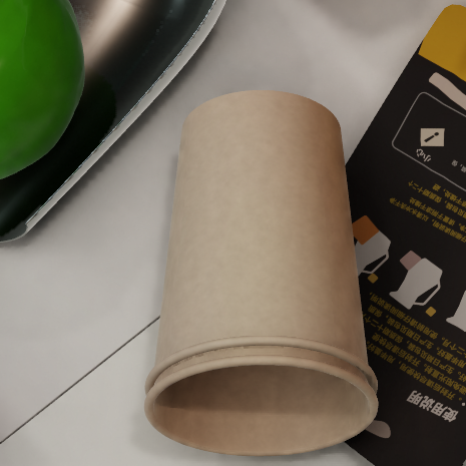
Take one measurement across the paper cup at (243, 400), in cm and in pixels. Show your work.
Actual span ≈ 7.0 cm
Edges: (144, 400), (377, 400)
Span in the image = 377 - 144 = 233 px
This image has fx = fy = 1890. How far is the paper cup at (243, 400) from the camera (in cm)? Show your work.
Depth = focal length × actual span / span in the image = 1890 × 7.0 / 233 = 56.8 cm
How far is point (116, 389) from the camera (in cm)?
62.9
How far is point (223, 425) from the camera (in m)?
0.607
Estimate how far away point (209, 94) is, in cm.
66.6
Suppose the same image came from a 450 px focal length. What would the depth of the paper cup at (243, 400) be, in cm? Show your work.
Depth = focal length × actual span / span in the image = 450 × 7.0 / 233 = 13.5 cm
